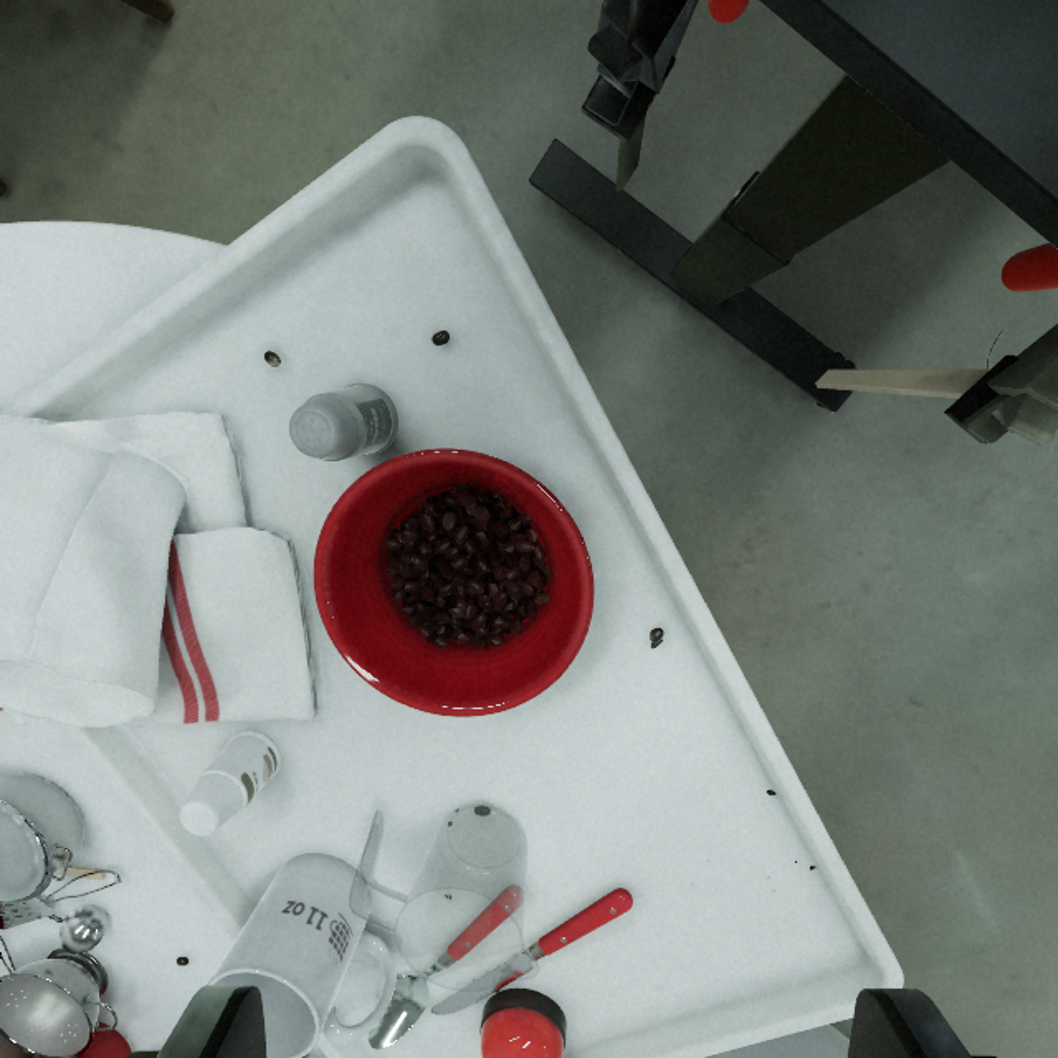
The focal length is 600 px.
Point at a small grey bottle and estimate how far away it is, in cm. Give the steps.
Location: (354, 430)
Endpoints: (338, 390), (349, 457)
Size in pixels = sqrt((349 - 338)**2 + (457 - 390)**2) = 68 px
Actual size ~ 3.7 cm
Distance = focal length * actual size / size in pixels = 600 * 3.7 / 68 = 32.6 cm
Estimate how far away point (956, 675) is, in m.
1.130
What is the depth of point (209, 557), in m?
0.393
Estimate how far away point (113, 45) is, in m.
1.005
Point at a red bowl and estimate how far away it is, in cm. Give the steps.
Location: (351, 548)
Endpoints: (353, 482), (553, 682)
Size in pixels = sqrt((553 - 353)**2 + (682 - 482)**2) = 283 px
Actual size ~ 16.2 cm
Distance = focal length * actual size / size in pixels = 600 * 16.2 / 283 = 34.3 cm
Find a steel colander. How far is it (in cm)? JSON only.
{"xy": [50, 996], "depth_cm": 54.3}
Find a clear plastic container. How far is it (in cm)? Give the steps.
Location: (460, 873)
Endpoints: (349, 906), (525, 893)
Size in pixels = sqrt((525 - 349)**2 + (906 - 893)**2) = 176 px
Actual size ~ 11.2 cm
Distance = focal length * actual size / size in pixels = 600 * 11.2 / 176 = 38.2 cm
